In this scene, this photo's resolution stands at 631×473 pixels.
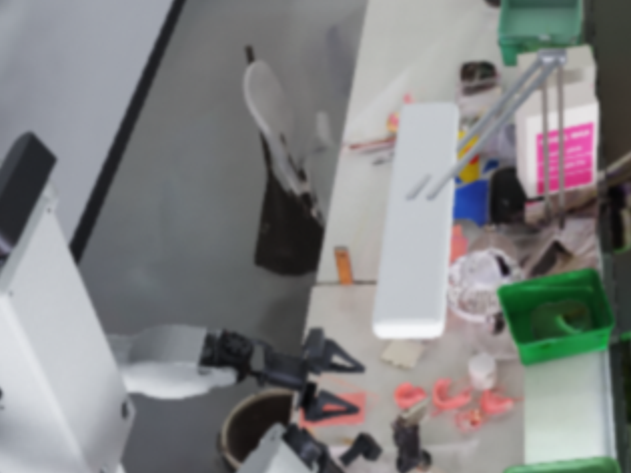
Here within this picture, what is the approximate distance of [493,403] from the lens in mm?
1964

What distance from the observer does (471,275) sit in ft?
6.540

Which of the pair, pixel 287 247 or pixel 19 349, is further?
pixel 287 247

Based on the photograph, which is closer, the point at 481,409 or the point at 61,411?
the point at 61,411

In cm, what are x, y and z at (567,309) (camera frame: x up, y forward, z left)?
(-12.3, 187.3, -42.9)

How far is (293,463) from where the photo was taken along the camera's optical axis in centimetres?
160.2

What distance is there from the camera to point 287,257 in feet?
11.537

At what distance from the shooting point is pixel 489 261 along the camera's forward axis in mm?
2021

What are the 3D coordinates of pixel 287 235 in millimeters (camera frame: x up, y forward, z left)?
(2, 3477, 84)

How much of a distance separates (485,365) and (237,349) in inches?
18.15

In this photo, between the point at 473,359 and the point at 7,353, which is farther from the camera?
the point at 473,359

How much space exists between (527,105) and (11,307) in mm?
1100

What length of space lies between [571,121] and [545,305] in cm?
38.8

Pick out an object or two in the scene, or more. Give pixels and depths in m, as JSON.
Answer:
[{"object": "green storage bin", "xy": [519, 305], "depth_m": 1.935}]

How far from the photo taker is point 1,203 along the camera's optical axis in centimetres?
129.2

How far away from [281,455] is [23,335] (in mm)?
414

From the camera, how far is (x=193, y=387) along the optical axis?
72.62 inches

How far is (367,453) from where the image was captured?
1.757 metres
